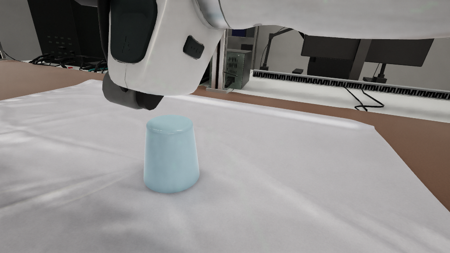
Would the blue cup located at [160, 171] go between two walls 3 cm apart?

nope

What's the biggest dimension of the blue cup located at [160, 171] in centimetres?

10.3 cm

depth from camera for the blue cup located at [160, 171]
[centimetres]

24.9 cm

